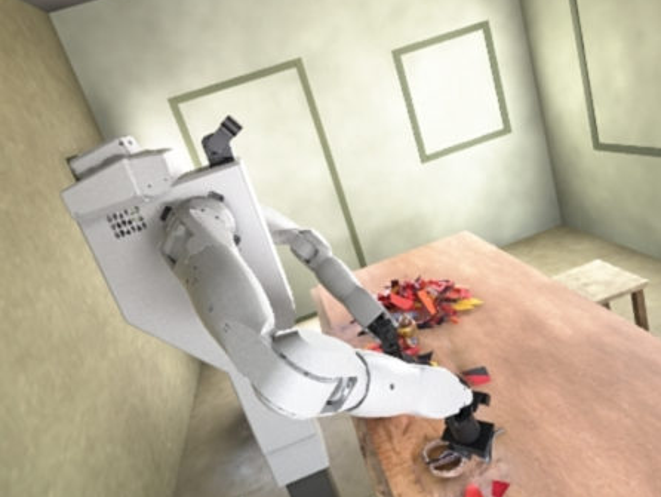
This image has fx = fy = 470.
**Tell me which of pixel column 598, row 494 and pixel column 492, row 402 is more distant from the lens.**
pixel column 492, row 402

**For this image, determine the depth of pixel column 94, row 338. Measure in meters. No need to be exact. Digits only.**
2.3

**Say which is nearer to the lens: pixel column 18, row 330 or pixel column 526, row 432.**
pixel column 526, row 432

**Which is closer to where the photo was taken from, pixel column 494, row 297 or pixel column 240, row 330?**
pixel column 240, row 330

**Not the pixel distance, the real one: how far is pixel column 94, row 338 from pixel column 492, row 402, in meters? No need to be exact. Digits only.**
1.8

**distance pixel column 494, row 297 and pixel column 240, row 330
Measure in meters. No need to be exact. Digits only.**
1.5

